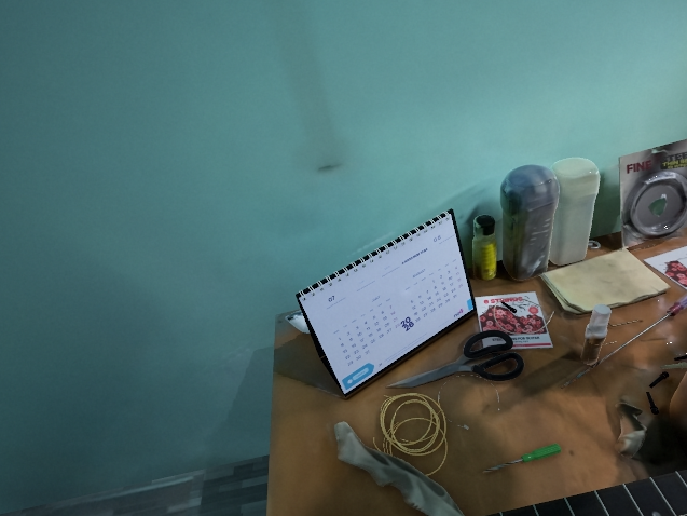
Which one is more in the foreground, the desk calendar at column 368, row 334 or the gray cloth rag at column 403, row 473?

In this photo, of the desk calendar at column 368, row 334 and the gray cloth rag at column 403, row 473, the one closer to the camera is the gray cloth rag.

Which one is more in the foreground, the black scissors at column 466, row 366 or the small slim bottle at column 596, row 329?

In this photo, of the black scissors at column 466, row 366 and the small slim bottle at column 596, row 329, the one closer to the camera is the small slim bottle.

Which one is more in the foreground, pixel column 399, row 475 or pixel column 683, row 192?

In this photo, of pixel column 399, row 475 and pixel column 683, row 192, the one closer to the camera is pixel column 399, row 475.

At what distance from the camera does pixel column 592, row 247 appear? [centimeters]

The picture puts pixel column 592, row 247 at a depth of 67.1cm.

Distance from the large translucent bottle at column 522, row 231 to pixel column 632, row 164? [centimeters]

The segment joining pixel column 632, row 164 and the large translucent bottle at column 522, row 231 has a length of 20.2cm.

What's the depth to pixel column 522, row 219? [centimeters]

The estimated depth of pixel column 522, row 219 from the camera is 57.6cm.

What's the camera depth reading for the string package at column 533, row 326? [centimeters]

The string package at column 533, row 326 appears at a camera distance of 58.7cm.

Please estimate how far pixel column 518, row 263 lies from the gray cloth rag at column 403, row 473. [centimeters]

From pixel column 518, row 263 to the gray cloth rag at column 403, row 473 it is 36.5cm.

